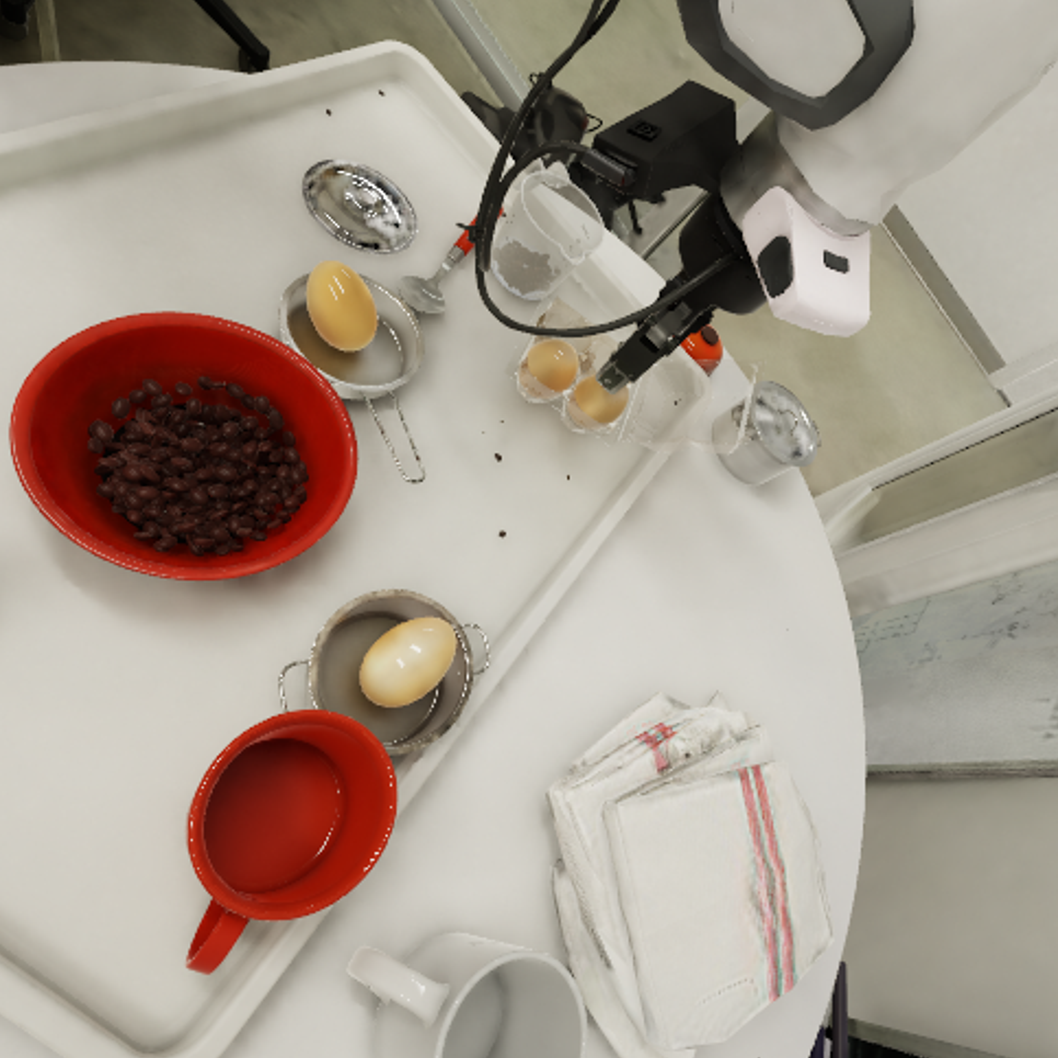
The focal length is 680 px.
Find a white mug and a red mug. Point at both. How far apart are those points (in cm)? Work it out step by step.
White mug: at (502, 1056), depth ≈ 38.8 cm
Red mug: at (270, 791), depth ≈ 38.3 cm
Gap in the image plane ≈ 20.1 cm
Depth gap = 38.8 - 38.3 = 0.5 cm
Total distance = sqrt(gap in the image plane^2 + depth gap^2) = sqrt(20.1^2 + 0.5^2) = 20.1 cm
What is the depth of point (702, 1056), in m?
0.48
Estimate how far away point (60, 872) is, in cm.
32.5
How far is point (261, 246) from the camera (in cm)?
50.4
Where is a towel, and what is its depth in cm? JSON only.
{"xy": [706, 958], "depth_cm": 43.1}
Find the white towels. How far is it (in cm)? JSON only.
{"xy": [610, 951], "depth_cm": 42.7}
